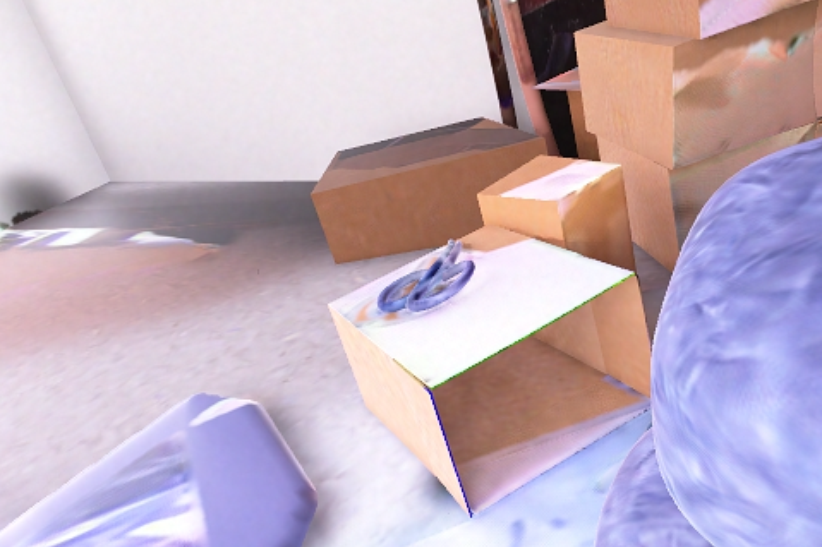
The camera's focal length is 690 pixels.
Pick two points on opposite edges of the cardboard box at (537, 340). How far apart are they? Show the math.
Physical size ~ 40.5 cm
Edge pixels: (381, 419), (641, 289)
Apparent size = sqrt((641 - 381)**2 + (419 - 289)**2) = 291 px
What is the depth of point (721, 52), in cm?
100.2
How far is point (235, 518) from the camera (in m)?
0.891
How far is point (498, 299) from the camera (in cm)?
89.3
